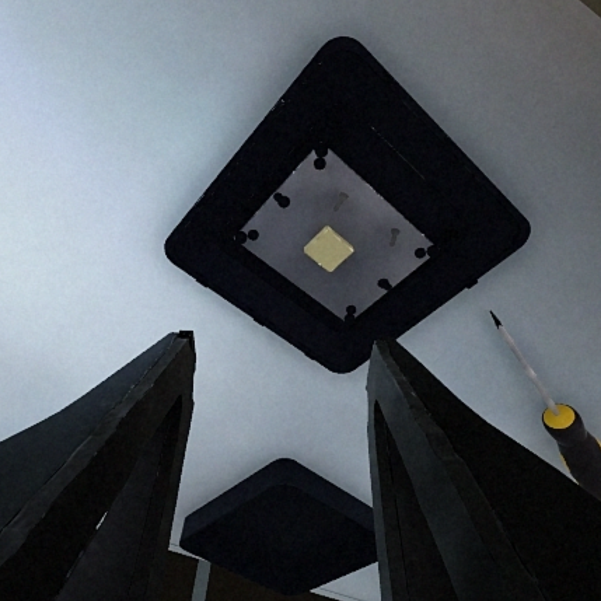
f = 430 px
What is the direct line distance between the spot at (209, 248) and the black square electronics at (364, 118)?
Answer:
Approx. 8.0 centimeters.
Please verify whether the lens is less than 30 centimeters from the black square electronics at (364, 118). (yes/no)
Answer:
Yes.
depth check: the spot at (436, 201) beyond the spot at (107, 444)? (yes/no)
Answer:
Yes.
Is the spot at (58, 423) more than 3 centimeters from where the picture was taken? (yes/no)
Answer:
Yes.
